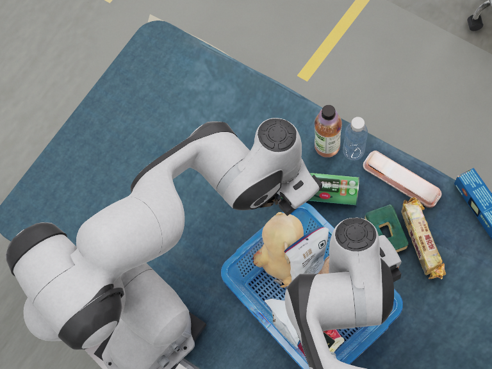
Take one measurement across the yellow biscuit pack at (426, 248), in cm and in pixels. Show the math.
True span ≈ 18.9 cm
Edge pixels: (409, 200), (436, 277)
Span in pixels = sqrt((436 - 409)^2 + (277 - 200)^2) = 82 px
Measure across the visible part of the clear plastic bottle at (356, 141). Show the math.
True span ≈ 5.1 cm
Edge pixels: (344, 140), (365, 143)
Span in pixels = sqrt((365 - 344)^2 + (143 - 140)^2) = 21 px
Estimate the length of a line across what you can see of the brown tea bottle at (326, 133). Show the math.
True span ≈ 5.9 cm
Edge pixels: (315, 133), (340, 133)
Span in pixels = 340 - 315 = 25 px
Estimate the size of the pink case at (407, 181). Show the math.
True span ≈ 19.9 cm
Edge pixels: (366, 157), (438, 200)
Span in pixels = sqrt((438 - 366)^2 + (200 - 157)^2) = 84 px
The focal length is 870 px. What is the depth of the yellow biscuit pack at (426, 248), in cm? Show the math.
Depth = focal length * true span / span in pixels = 870 * 18.9 / 82 = 200.5 cm
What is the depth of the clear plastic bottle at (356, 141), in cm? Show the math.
Depth = focal length * true span / span in pixels = 870 * 5.1 / 21 = 211.3 cm
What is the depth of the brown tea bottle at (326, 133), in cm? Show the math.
Depth = focal length * true span / span in pixels = 870 * 5.9 / 25 = 205.3 cm
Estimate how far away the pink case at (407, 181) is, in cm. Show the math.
Depth = focal length * true span / span in pixels = 870 * 19.9 / 84 = 206.1 cm
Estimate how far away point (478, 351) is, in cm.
196.6
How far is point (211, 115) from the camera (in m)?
2.216
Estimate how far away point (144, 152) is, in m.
2.192
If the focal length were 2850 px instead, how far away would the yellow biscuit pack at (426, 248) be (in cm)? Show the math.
Depth = focal length * true span / span in pixels = 2850 * 18.9 / 82 = 656.9 cm
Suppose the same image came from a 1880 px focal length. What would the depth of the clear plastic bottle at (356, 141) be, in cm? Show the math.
Depth = focal length * true span / span in pixels = 1880 * 5.1 / 21 = 456.6 cm
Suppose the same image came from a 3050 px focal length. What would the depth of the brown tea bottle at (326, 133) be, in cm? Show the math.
Depth = focal length * true span / span in pixels = 3050 * 5.9 / 25 = 719.8 cm
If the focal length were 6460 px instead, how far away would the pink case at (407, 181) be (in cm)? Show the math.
Depth = focal length * true span / span in pixels = 6460 * 19.9 / 84 = 1530.4 cm
